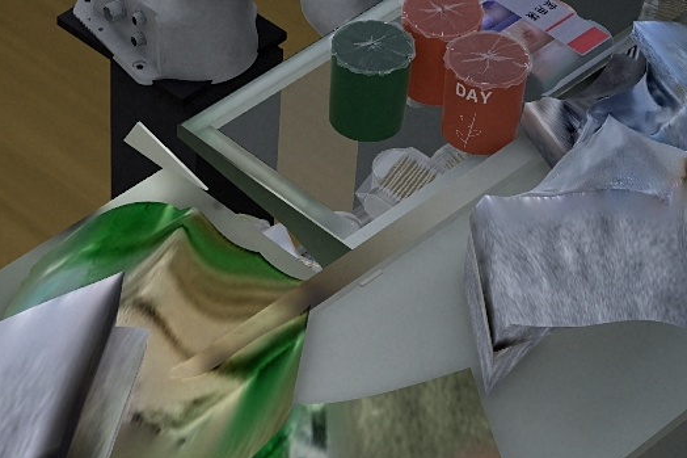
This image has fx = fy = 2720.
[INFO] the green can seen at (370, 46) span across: 0.07 m
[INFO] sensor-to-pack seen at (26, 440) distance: 2.18 m
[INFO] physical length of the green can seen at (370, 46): 0.12 m
